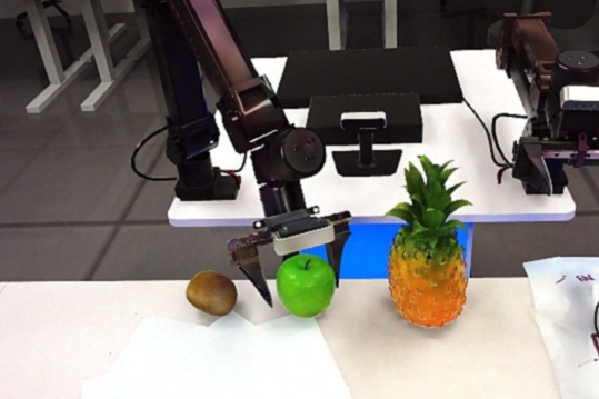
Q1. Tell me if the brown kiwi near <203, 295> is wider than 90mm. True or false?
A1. False

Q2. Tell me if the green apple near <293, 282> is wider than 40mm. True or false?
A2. True

